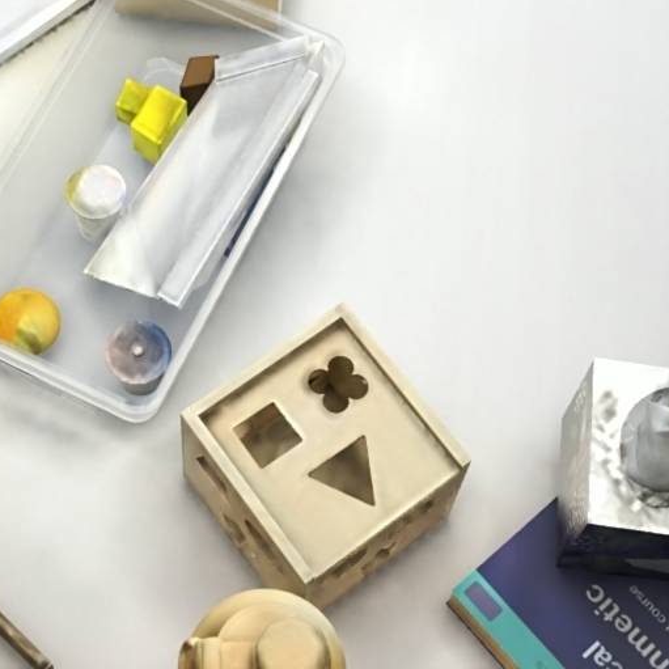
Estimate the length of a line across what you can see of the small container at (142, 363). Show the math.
Actual size ≈ 5.5 cm
Edges: (121, 386), (152, 323)
Size in pixels = √((152 − 121)² + (386 − 323)²) = 70 px
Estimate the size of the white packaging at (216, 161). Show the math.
Actual size ≈ 22.0 cm
Edges: (135, 293), (293, 38)
Size in pixels = √((293 − 135)² + (293 − 38)²) = 300 px
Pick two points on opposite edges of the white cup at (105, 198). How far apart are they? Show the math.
Actual size ≈ 4.2 cm
Edges: (74, 214), (125, 189)
Size in pixels = √((125 − 74)² + (214 − 189)²) = 57 px
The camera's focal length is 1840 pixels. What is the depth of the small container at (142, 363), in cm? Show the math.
Distance = focal length × actual size / size in pixels = 1840 × 5.5 / 70 = 144.6 cm
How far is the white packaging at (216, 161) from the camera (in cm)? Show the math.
Distance = focal length × actual size / size in pixels = 1840 × 22.0 / 300 = 134.9 cm
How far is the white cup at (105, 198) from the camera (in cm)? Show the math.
Distance = focal length × actual size / size in pixels = 1840 × 4.2 / 57 = 135.6 cm
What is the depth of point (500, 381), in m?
1.384
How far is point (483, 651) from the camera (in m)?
1.297
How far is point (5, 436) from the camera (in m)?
1.367
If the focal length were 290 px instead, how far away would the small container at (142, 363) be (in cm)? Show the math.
Distance = focal length × actual size / size in pixels = 290 × 5.5 / 70 = 22.8 cm
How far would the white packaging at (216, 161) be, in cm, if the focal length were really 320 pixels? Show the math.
Distance = focal length × actual size / size in pixels = 320 × 22.0 / 300 = 23.5 cm
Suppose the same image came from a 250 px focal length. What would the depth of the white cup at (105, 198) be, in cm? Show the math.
Distance = focal length × actual size / size in pixels = 250 × 4.2 / 57 = 18.4 cm
